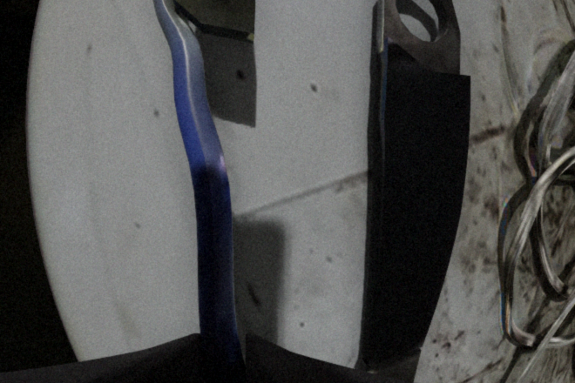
Input: How far should the hand move laterally to line up with the black handled adjustable wrench? Use mm.
Output: 61 to the right
Input: Does the robot need to move its hand up or down, as its camera sees things, to point at the black handled adjustable wrench?
Output: up
Input: So how far away from us is the black handled adjustable wrench in this picture? Use mm. Leave out the unit.
Output: 99
